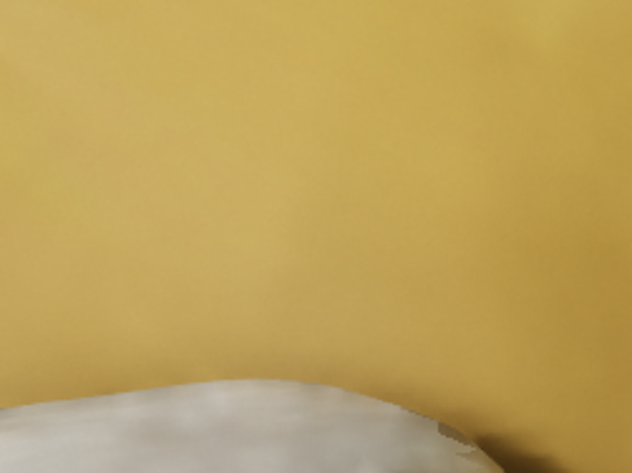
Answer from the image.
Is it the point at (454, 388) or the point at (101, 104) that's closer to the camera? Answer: The point at (454, 388).
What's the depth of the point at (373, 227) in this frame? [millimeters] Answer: 225 mm.
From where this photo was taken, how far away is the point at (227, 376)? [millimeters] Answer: 219 mm.
